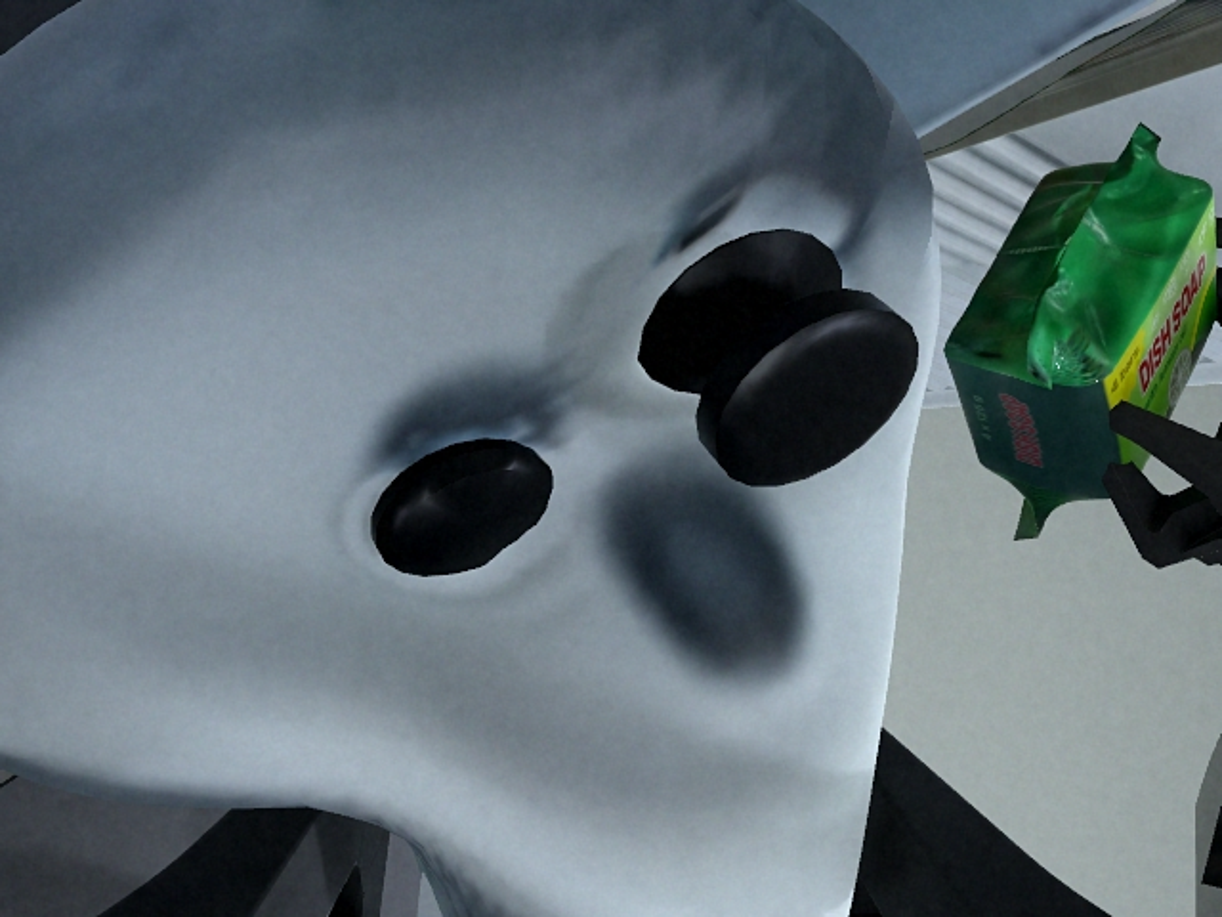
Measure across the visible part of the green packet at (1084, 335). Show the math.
Actual size ≈ 12.7 cm
Endpoints: (1002, 477), (1178, 174)
Size in pixels = √((1178 − 1002)² + (477 − 174)²) = 350 px
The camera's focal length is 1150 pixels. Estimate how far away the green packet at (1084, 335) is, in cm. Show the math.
Depth = focal length × actual size / size in pixels = 1150 × 12.7 / 350 = 41.7 cm
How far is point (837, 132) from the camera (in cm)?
6.1
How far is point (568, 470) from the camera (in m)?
0.063
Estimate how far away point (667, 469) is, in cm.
6.6
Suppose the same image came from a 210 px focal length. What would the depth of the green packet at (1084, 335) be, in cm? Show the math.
Depth = focal length × actual size / size in pixels = 210 × 12.7 / 350 = 7.6 cm
